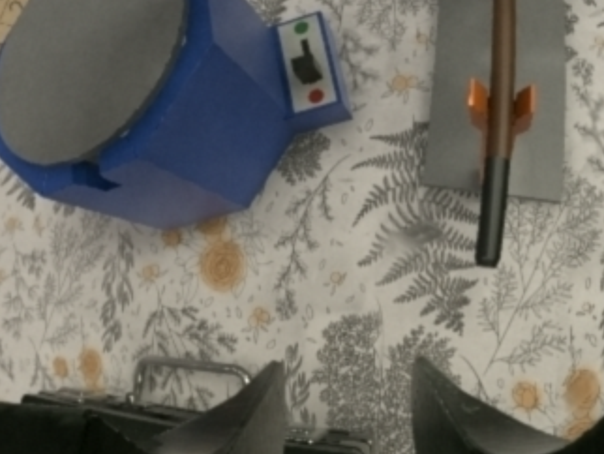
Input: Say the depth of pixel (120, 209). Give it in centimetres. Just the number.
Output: 35
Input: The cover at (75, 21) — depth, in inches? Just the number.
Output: 12
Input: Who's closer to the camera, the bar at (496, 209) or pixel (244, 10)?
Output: bar at (496, 209)
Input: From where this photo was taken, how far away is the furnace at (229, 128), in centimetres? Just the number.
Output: 33
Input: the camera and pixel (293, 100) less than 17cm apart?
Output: no
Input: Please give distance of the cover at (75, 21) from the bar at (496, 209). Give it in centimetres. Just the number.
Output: 28
